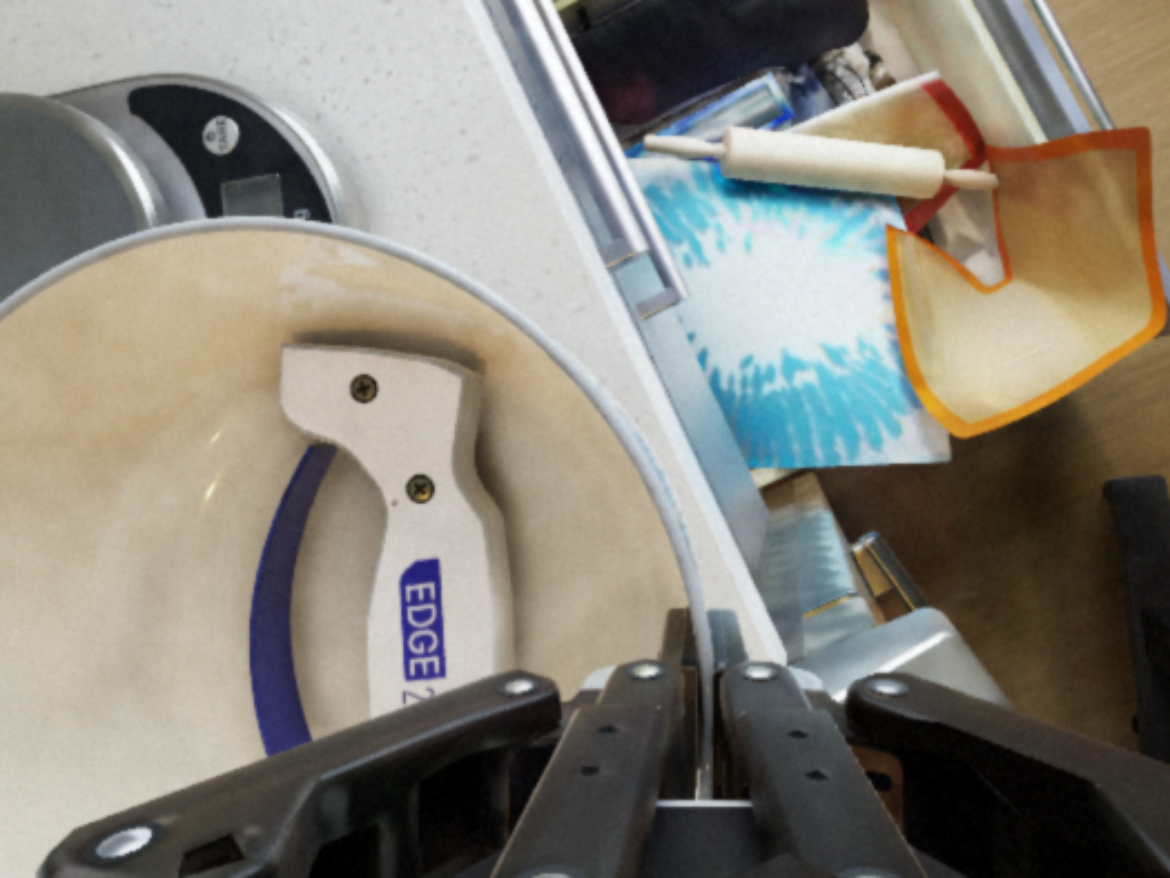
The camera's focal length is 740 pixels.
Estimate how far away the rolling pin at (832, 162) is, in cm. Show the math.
Real size ≈ 44.7 cm
Endpoints: (644, 142), (998, 181)
Apparent size = √((998 − 644)² + (181 − 142)²) = 356 px
Depth = focal length × real size / apparent size = 740 × 44.7 / 356 = 92.9 cm
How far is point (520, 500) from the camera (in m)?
0.197
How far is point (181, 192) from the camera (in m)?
0.286
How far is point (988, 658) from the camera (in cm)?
111.2
